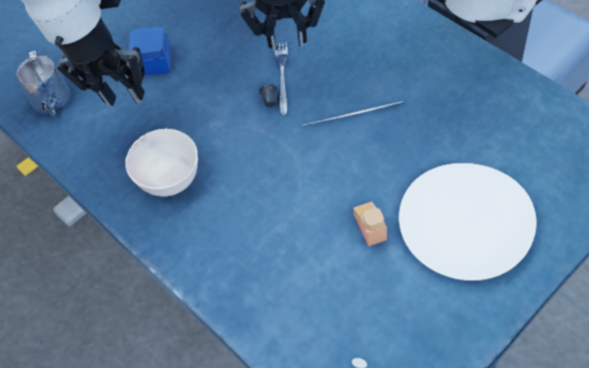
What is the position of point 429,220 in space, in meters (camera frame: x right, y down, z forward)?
(0.209, 0.056, 1.238)

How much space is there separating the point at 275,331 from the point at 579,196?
51.4 centimetres

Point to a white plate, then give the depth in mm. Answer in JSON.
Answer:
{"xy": [478, 243], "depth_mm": 1210}

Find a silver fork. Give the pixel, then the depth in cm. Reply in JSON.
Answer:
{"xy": [280, 58], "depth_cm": 143.5}

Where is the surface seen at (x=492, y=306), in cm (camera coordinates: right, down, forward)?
(28.5, 17.6, 115.7)

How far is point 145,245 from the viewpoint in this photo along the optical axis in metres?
1.265

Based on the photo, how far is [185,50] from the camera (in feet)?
4.873

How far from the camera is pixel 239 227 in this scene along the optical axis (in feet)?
4.157

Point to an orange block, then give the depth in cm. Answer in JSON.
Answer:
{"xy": [369, 215], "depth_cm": 119.1}

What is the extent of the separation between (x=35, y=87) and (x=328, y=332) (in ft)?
2.147

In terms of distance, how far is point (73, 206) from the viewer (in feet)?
7.188

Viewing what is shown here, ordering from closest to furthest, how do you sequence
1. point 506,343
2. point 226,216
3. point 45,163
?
point 506,343
point 226,216
point 45,163

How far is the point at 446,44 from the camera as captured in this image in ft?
4.701

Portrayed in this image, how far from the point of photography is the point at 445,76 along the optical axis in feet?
4.574

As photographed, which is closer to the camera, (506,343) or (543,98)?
(506,343)

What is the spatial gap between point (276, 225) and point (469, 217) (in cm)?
30.0

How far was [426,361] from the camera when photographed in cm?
112.2

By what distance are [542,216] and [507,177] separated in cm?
8.0

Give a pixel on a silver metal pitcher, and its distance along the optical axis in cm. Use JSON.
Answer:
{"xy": [50, 94], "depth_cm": 139.4}

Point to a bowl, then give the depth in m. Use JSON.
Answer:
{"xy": [176, 167], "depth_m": 1.336}

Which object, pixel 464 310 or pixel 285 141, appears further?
pixel 285 141

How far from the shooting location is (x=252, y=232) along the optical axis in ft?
4.135
